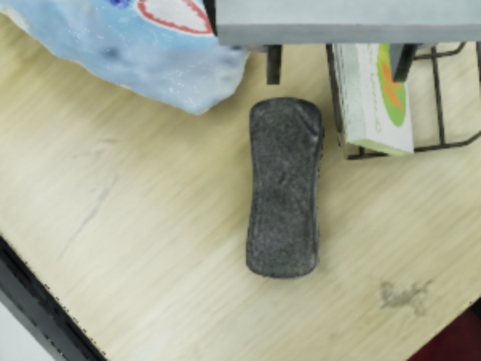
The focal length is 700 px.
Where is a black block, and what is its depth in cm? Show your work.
Pixel: (286, 235)
Opposite edges: (282, 279), (287, 97)
Apparent size = sqrt((287 - 282)^2 + (279 - 97)^2) = 182 px
Real size: about 12.7 cm
Distance from the camera = focal length * real size / apparent size = 700 * 12.7 / 182 = 48.8 cm
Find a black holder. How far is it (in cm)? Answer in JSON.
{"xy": [435, 147], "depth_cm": 50.8}
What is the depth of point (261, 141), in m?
0.492
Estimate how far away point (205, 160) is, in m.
0.525
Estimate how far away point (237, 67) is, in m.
0.496
